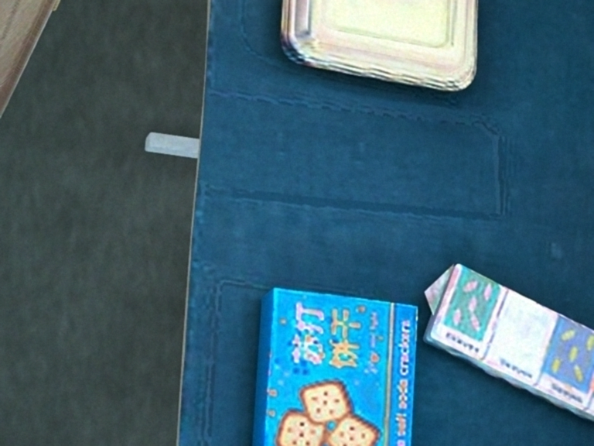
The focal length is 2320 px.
Query: What distance is the long patterned package at pixel (464,307) from the camera at?
Result: Looks like 2.27m.
Query: quick q: point (271,422) under 5.4m from the cam?
Result: Yes.
Query: Compute the norm of the vector from point (314,248) to the long patterned package at pixel (464,307).
Result: About 0.16m apart.
Query: Guess how far point (290,273) is from the lens.
Result: About 2.27m.
